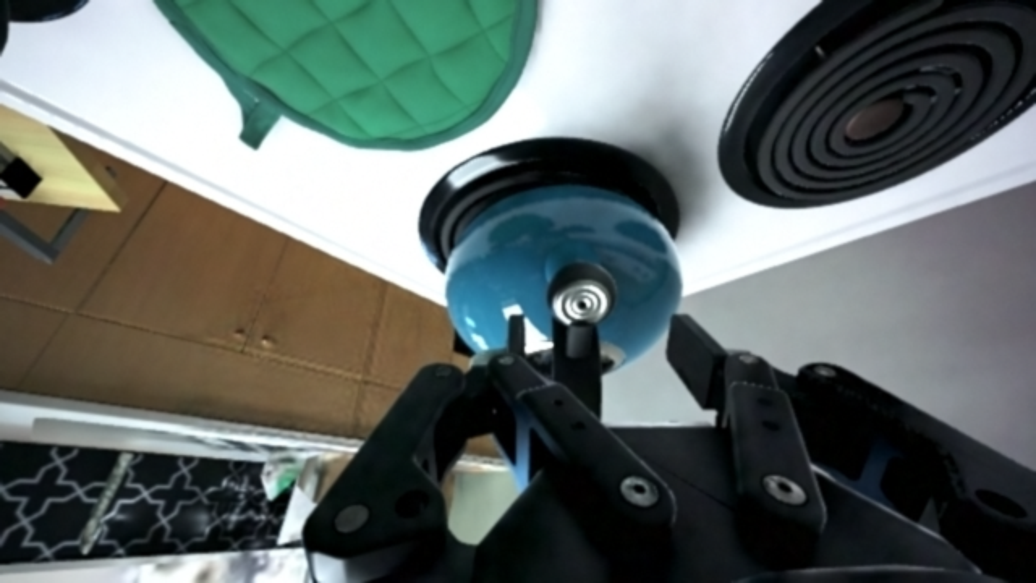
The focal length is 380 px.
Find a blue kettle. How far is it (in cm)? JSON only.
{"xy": [568, 256], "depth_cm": 22.5}
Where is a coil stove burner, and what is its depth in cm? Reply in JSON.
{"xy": [926, 138], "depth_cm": 25.7}
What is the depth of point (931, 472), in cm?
8.2
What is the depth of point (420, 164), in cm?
29.1
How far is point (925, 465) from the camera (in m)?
0.083
